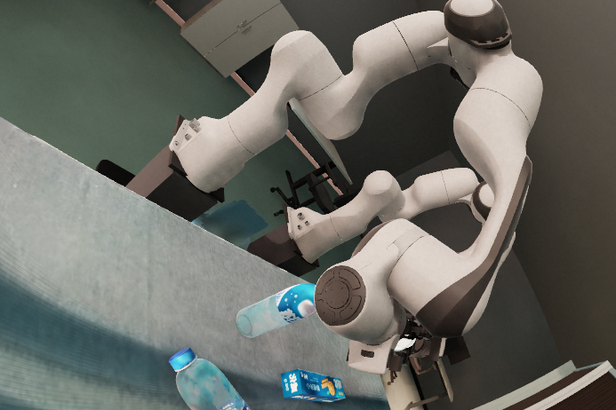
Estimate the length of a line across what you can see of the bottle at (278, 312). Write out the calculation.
True span ≈ 5.7 cm
Endpoints: (272, 295), (284, 325)
Span in pixels = √((284 - 272)² + (325 - 295)²) = 32 px
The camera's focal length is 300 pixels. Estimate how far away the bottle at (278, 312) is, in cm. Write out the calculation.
Distance = focal length × true span / span in pixels = 300 × 5.7 / 32 = 53.4 cm
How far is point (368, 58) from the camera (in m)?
0.443
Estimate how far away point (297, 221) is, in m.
1.021
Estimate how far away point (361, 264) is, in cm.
33.4
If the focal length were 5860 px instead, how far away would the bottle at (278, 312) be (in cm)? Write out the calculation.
Distance = focal length × true span / span in pixels = 5860 × 5.7 / 32 = 1043.8 cm
